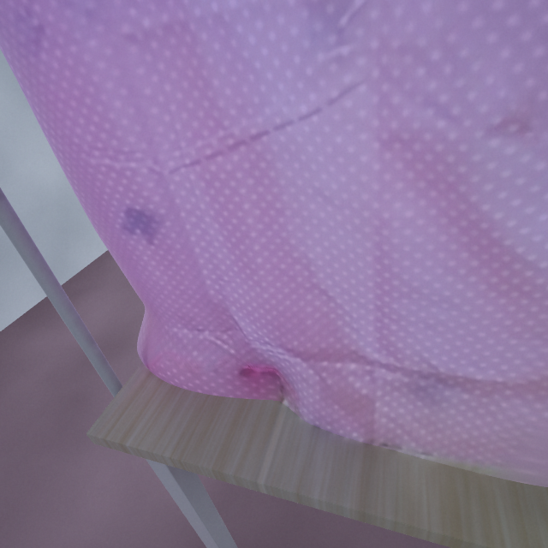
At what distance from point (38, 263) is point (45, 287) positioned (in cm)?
3.4

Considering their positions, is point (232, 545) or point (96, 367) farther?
point (232, 545)

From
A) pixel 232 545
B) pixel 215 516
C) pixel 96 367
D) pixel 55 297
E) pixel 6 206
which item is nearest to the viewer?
pixel 6 206

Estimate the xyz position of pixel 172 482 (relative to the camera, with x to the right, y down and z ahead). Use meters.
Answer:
(-0.169, 0.347, 0.562)

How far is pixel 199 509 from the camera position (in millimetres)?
628

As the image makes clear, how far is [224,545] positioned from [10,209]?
0.784 m

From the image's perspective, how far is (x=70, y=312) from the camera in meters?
0.459

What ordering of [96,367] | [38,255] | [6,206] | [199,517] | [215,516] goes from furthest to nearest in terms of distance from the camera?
[215,516] > [199,517] > [96,367] > [38,255] > [6,206]

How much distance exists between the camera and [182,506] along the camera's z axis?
62.3 cm

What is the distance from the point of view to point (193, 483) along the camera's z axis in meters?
0.606

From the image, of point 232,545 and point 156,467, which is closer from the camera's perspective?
point 156,467

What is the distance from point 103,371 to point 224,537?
0.506 m

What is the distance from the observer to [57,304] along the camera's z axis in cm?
44.5

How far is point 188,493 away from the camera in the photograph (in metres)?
0.592

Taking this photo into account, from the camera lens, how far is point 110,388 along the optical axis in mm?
541

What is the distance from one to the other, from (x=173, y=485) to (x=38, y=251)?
0.434 m

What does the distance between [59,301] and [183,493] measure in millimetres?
387

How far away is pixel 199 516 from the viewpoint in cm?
63.1

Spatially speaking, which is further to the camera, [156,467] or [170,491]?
[170,491]

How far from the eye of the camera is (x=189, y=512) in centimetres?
63.2

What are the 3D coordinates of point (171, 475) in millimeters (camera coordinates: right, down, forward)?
(-165, 325, 544)

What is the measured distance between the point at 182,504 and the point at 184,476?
3.46 inches

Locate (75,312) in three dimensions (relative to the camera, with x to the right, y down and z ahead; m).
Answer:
(-0.274, 0.054, 0.466)
